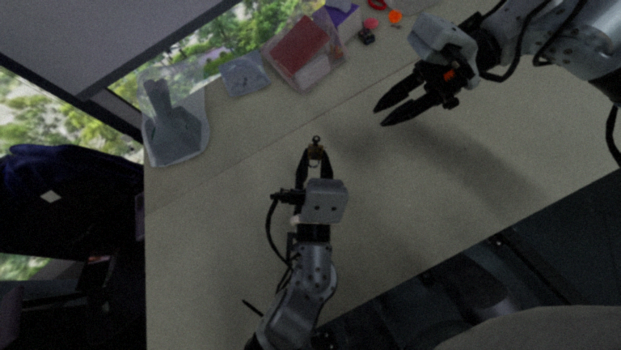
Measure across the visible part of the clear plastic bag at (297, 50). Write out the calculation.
Real size ~ 19.2 cm
Edge pixels: (276, 69), (332, 22)
Size in pixels = sqrt((332 - 276)**2 + (69 - 22)**2) = 73 px
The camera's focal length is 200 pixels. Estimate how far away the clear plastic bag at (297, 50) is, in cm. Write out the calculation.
Depth = focal length * real size / size in pixels = 200 * 19.2 / 73 = 52.6 cm
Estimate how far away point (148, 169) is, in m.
0.626
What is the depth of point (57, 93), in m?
0.802
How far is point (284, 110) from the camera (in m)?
0.576
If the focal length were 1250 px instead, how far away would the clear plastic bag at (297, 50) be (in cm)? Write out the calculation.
Depth = focal length * real size / size in pixels = 1250 * 19.2 / 73 = 328.8 cm
